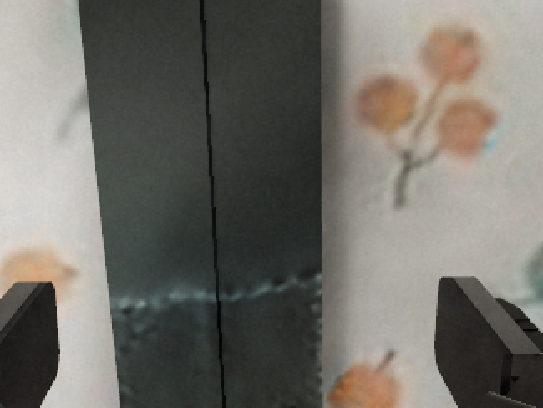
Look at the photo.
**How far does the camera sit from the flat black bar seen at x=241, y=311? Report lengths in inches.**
7.7

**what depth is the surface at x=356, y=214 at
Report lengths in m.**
0.206

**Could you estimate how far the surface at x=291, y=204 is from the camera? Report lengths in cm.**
18.7

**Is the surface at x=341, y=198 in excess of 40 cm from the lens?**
no

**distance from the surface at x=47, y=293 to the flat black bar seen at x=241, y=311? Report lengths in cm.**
7.1

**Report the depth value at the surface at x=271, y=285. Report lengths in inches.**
7.6

